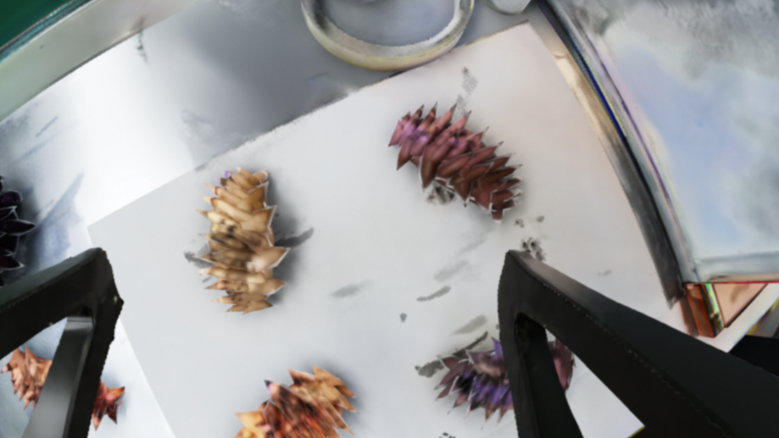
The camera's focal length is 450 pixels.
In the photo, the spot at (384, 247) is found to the right of the gripper.
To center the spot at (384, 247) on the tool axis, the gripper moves 1.1 inches to the right and 2.2 inches down.
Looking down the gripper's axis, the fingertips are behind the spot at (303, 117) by 4.8 inches.
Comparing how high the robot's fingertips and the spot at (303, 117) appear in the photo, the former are lower.
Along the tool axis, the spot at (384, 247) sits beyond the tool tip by 3.3 inches.
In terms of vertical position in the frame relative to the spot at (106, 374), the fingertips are further up.
